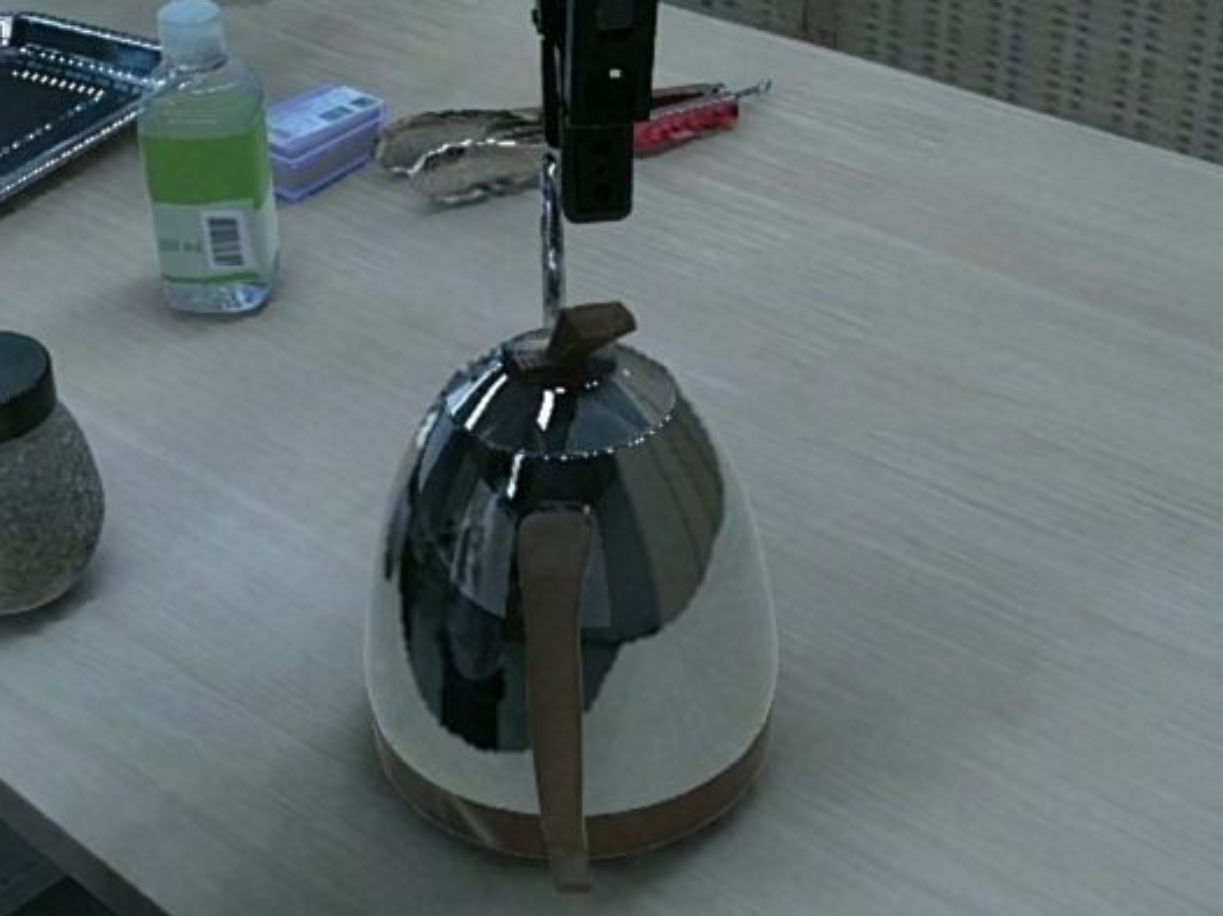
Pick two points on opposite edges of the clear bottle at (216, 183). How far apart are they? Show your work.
Physical size: about 6.3 cm
Endpoints: (147, 191), (272, 178)
Size in the image = sqrt((272 - 147)^2 + (191 - 178)^2) = 126 px
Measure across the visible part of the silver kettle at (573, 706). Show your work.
Physical size: about 14.1 cm
Endpoints: (560, 456), (583, 892)
Size in the image = sqrt((583 - 560)^2 + (892 - 456)^2) = 437 px
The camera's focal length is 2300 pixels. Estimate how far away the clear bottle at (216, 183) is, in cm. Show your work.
Distance from the camera = focal length * physical size / size in the image = 2300 * 6.3 / 126 = 115.0 cm
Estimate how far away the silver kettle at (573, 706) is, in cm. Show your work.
Distance from the camera = focal length * physical size / size in the image = 2300 * 14.1 / 437 = 74.2 cm
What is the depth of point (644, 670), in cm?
77.5
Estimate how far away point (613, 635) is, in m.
0.768
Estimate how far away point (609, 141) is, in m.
0.703
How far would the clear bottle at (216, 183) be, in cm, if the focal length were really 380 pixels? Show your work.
Distance from the camera = focal length * physical size / size in the image = 380 * 6.3 / 126 = 19.0 cm
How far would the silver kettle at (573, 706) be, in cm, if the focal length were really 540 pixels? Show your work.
Distance from the camera = focal length * physical size / size in the image = 540 * 14.1 / 437 = 17.4 cm
